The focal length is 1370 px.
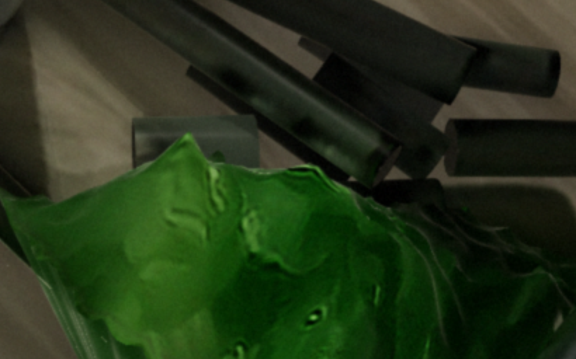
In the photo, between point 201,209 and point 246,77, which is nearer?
point 201,209

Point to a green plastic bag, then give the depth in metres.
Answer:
[183,265], 0.548 metres

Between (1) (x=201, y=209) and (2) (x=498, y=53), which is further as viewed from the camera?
(2) (x=498, y=53)

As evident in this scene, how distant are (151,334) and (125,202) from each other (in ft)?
0.176

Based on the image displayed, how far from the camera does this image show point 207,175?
541 millimetres

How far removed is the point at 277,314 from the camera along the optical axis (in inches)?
22.20

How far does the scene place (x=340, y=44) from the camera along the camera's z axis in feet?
2.137

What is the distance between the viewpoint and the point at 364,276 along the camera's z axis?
55.2cm

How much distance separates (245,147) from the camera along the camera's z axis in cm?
63.9

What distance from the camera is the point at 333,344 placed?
0.539 metres

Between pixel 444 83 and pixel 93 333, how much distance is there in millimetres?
212

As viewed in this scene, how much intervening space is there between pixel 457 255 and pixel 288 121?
98 millimetres

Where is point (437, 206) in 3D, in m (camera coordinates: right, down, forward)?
(0.071, 0.013, 0.642)

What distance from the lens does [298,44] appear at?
2.239 ft

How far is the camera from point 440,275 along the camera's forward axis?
584mm

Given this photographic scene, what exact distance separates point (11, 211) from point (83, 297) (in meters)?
0.065

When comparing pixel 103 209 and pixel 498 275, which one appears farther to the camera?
pixel 498 275

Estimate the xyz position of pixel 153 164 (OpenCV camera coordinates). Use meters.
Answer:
(-0.053, -0.006, 0.543)
